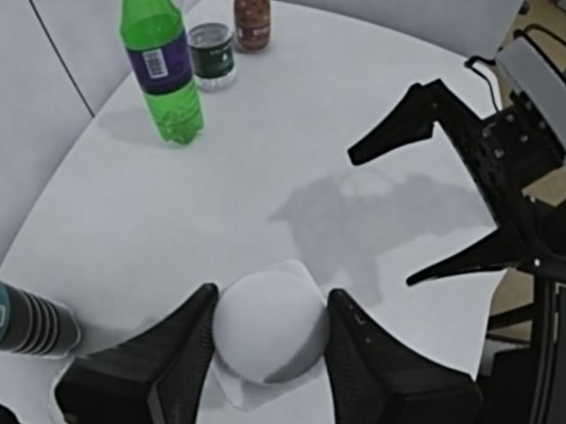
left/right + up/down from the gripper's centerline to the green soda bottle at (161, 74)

left: 0.108m, up: 0.105m

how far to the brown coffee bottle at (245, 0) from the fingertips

around 0.421m

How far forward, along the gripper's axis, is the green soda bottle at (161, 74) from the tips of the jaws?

around 0.198m

